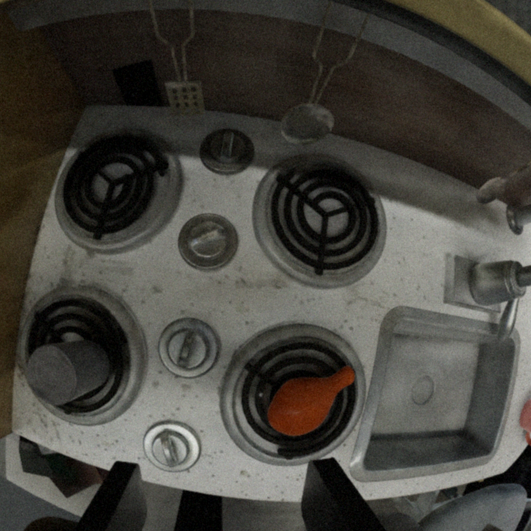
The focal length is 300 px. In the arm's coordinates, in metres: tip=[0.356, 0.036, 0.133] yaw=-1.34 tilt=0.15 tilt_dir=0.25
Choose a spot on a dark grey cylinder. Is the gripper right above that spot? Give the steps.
Dark grey cylinder: at (61, 371)
Going straight down, the gripper lands at: (222, 377)
Offset right in the image ≈ -0.107 m
Offset up in the image ≈ 0.014 m
Image right, in the arm's axes = (cos(yaw), sin(yaw)) = (cos(-1.34), sin(-1.34)) = (0.229, -0.973)
Image up, in the arm's axes = (-sin(yaw), cos(yaw)) = (0.973, 0.229)
Move = offset right · image right + offset up · image up = -0.107 · (0.229, -0.973) + 0.014 · (0.973, 0.229) = (-0.011, 0.107) m
New position = tip + move = (0.356, 0.036) + (-0.011, 0.107) = (0.345, 0.143) m
Length of the move = √((-0.011)² + 0.107²) = 0.108 m
Lined up (within 0.02 m)? 0.108 ≥ 0.02, so no
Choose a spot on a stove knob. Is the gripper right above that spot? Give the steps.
Stove knob: at (174, 453)
Going straight down, the gripper lands at: (222, 377)
Offset right in the image ≈ -0.042 m
Offset up in the image ≈ -0.068 m
Image right, in the arm's axes = (cos(yaw), sin(yaw)) = (cos(-1.34), sin(-1.34)) = (0.229, -0.973)
Image up, in the arm's axes = (-sin(yaw), cos(yaw)) = (0.973, 0.229)
Move = offset right · image right + offset up · image up = -0.042 · (0.229, -0.973) + (-0.068) · (0.973, 0.229) = (-0.076, 0.025) m
New position = tip + move = (0.356, 0.036) + (-0.076, 0.025) = (0.280, 0.061) m
Length of the move = √((-0.076)² + 0.025²) = 0.080 m
Lined up (within 0.02 m)? 0.080 ≥ 0.02, so no
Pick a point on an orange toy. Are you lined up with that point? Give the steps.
Orange toy: at (298, 414)
Going straight down, the gripper lands at: (222, 377)
Offset right in the image ≈ 0.057 m
Offset up in the image ≈ -0.021 m
Image right, in the arm's axes = (cos(yaw), sin(yaw)) = (cos(-1.34), sin(-1.34)) = (0.229, -0.973)
Image up, in the arm's axes = (-sin(yaw), cos(yaw)) = (0.973, 0.229)
Move = offset right · image right + offset up · image up = 0.057 · (0.229, -0.973) + (-0.021) · (0.973, 0.229) = (-0.007, -0.060) m
New position = tip + move = (0.356, 0.036) + (-0.007, -0.060) = (0.349, -0.024) m
Length of the move = √((-0.007)² + (-0.060)²) = 0.060 m
Lined up (within 0.02 m)? 0.060 ≥ 0.02, so no
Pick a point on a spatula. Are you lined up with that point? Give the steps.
Spatula: at (195, 82)
Going straight down, the gripper lands at: (222, 377)
Offset right in the image ≈ -0.019 m
Offset up in the image ≈ 0.211 m
Image right, in the arm's axes = (cos(yaw), sin(yaw)) = (cos(-1.34), sin(-1.34)) = (0.229, -0.973)
Image up, in the arm's axes = (-sin(yaw), cos(yaw)) = (0.973, 0.229)
Move = offset right · image right + offset up · image up = -0.019 · (0.229, -0.973) + 0.211 · (0.973, 0.229) = (0.201, 0.067) m
New position = tip + move = (0.356, 0.036) + (0.201, 0.067) = (0.557, 0.103) m
Length of the move = √(0.201² + 0.067²) = 0.212 m
Lined up (within 0.02 m)? 0.212 ≥ 0.02, so no
